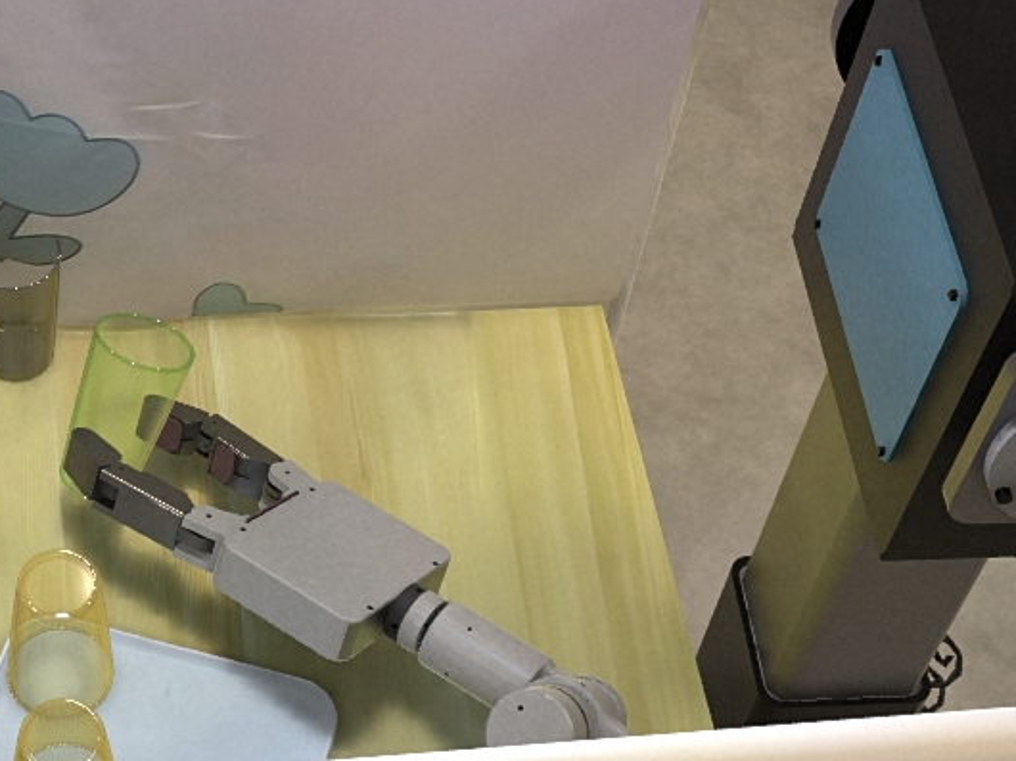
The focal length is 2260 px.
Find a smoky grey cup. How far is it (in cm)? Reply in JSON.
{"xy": [18, 340], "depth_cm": 188.2}
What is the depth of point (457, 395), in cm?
197.7
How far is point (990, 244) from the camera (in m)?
1.284
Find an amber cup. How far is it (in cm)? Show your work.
Location: (46, 633)
Edge pixels: (11, 630), (109, 627)
Apparent size = √((109 − 11)² + (630 − 627)²) = 98 px
True size ≈ 7.2 cm
Depth = focal length × true size ÷ apparent size = 2260 × 7.2 ÷ 98 = 166.0 cm
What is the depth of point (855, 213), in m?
1.491
